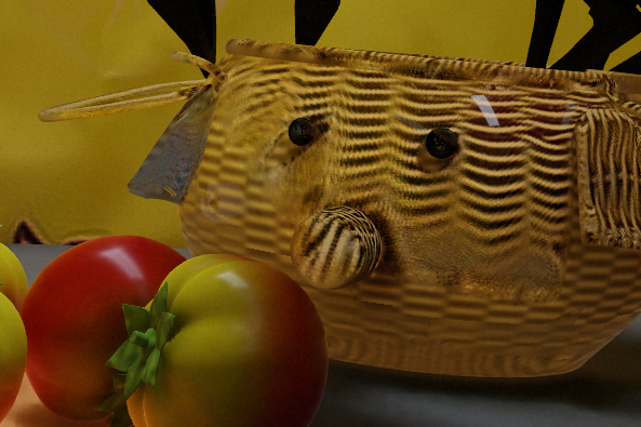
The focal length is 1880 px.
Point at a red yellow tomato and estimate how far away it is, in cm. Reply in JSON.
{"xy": [199, 336], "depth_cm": 59.4}
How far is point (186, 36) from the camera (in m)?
0.89
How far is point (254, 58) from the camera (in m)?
0.86
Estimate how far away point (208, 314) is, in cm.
59.8
